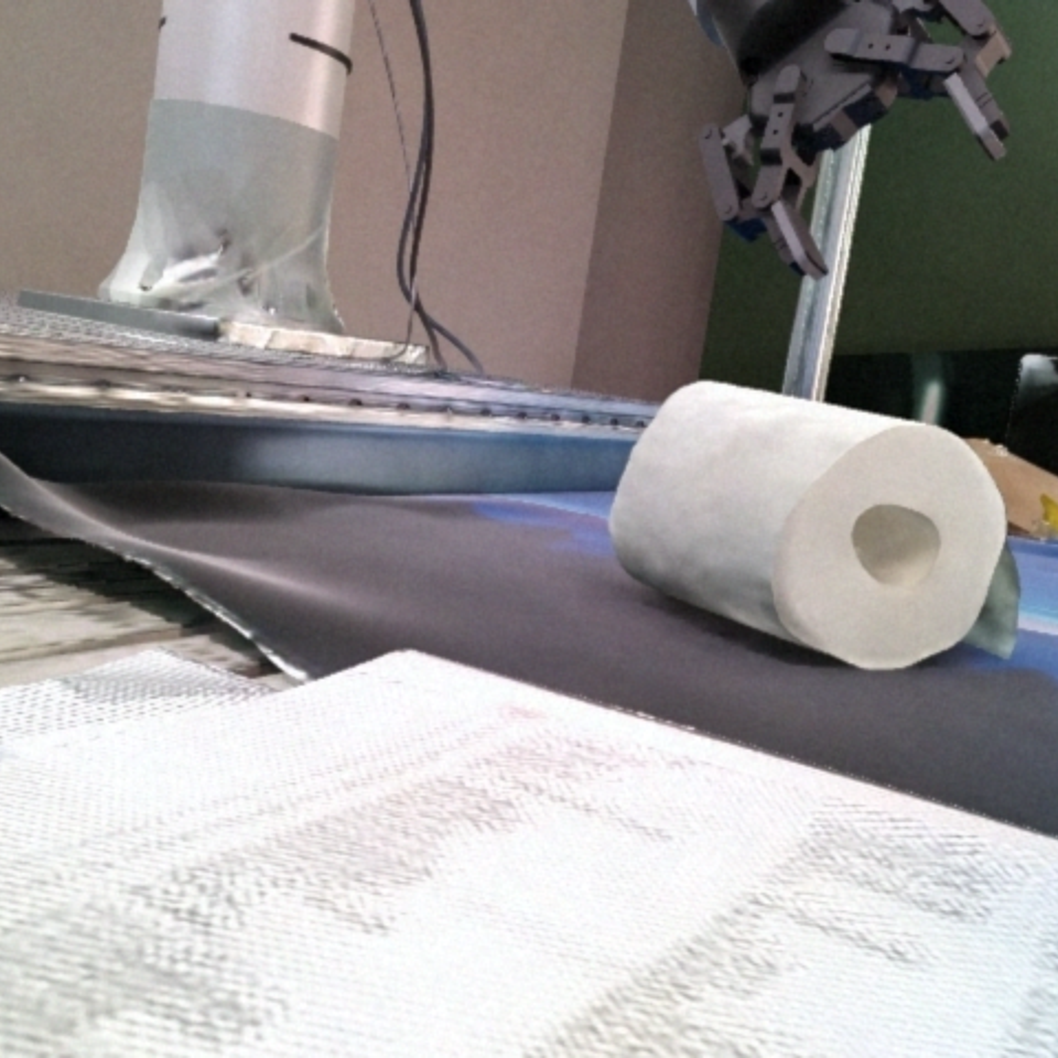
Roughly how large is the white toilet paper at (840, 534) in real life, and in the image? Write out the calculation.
True size ≈ 16.6 cm
Edges: (617, 489), (1017, 570)
Size in the image = sqrt((1017 - 617)^2 + (570 - 489)^2) = 408 px
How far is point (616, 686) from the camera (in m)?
0.370
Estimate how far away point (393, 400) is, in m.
0.701
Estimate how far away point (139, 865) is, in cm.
19.8
